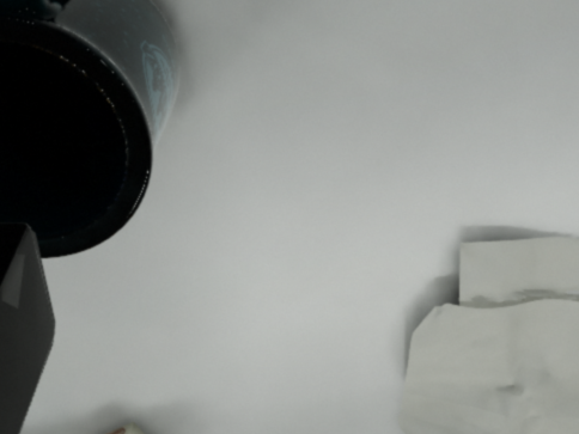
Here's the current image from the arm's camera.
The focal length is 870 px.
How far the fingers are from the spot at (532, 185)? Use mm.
320
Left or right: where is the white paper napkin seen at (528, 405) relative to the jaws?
right
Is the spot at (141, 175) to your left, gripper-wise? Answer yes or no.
yes
